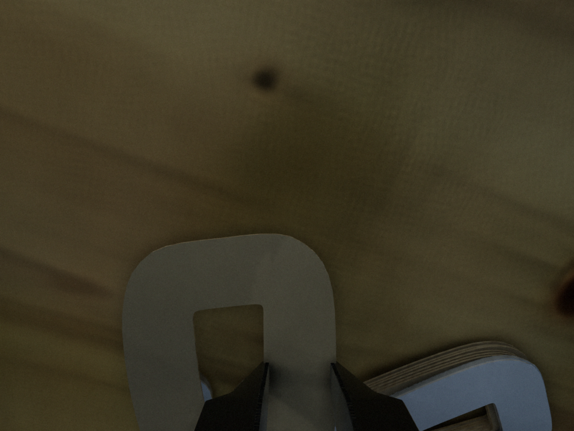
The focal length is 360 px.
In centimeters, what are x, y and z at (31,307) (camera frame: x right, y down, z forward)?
(-10.5, 3.8, 14.9)

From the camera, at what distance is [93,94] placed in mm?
120

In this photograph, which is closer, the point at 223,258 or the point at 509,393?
the point at 223,258

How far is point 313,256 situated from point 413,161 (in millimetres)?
56

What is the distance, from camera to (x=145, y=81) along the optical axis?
119mm

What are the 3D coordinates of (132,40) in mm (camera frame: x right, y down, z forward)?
(-49, -55, 115)

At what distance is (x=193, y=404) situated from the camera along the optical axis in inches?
4.58

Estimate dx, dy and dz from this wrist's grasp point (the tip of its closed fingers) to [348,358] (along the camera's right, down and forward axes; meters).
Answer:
(0.024, 0.014, 0.044)

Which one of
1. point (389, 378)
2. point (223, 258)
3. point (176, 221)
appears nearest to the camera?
point (223, 258)

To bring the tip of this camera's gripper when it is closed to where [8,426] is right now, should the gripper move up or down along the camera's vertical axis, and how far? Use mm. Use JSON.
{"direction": "down", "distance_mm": 51}

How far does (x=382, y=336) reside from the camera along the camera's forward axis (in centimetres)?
15.9

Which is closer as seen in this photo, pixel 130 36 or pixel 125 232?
pixel 130 36

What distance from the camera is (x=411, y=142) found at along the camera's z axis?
5.06 inches

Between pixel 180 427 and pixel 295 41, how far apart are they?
5.12 inches

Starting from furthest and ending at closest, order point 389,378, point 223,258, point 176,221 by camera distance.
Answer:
point 389,378 > point 176,221 > point 223,258

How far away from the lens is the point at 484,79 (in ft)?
0.398

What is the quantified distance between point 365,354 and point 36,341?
14.2 centimetres

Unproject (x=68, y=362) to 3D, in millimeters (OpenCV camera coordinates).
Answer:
(-96, 64, 160)

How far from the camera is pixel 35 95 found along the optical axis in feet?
0.394

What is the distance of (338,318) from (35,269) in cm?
12.4

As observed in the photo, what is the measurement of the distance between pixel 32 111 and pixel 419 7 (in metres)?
0.131

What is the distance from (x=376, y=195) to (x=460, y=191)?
0.103 ft

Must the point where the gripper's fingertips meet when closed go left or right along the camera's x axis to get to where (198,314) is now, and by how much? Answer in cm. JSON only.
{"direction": "left", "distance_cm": 4.1}

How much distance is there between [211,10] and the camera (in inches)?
4.43

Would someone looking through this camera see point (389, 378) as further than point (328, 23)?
Yes

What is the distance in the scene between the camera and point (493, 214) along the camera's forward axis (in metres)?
0.139

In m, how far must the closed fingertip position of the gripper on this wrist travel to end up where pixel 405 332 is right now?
0.062
